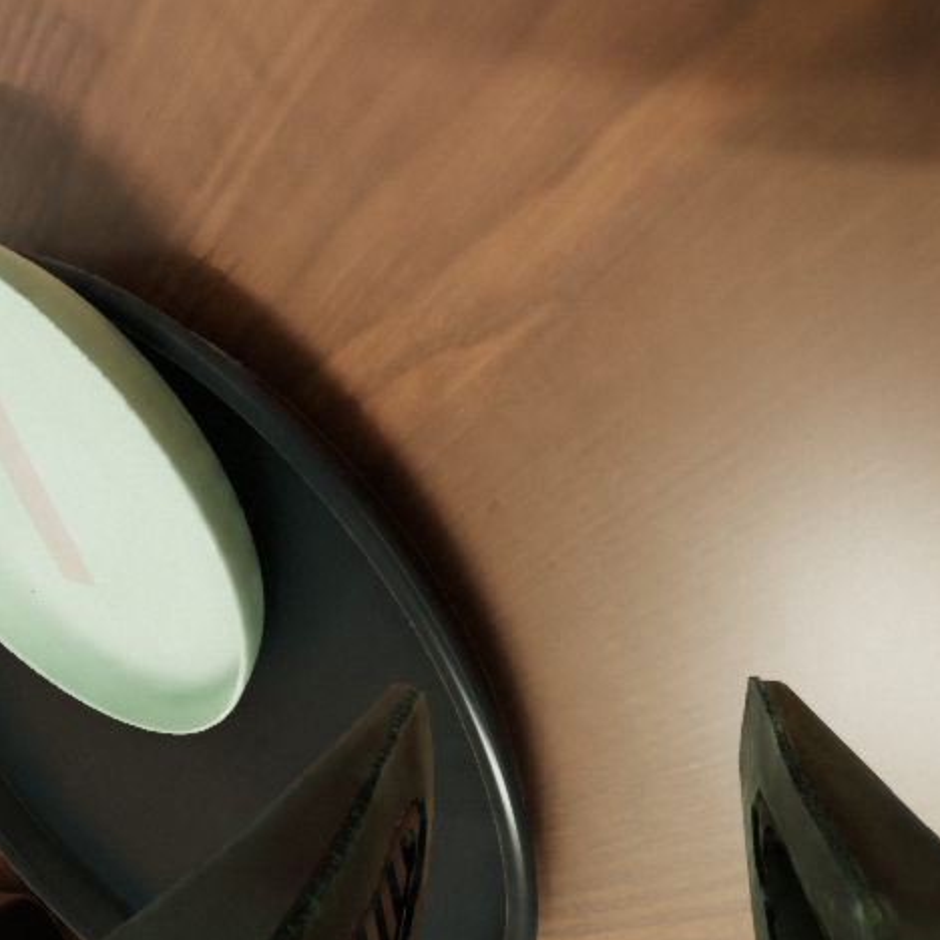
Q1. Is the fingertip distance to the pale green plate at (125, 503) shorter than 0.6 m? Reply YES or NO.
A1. YES

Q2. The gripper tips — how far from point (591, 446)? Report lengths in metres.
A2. About 0.119 m

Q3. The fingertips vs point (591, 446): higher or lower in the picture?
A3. Lower

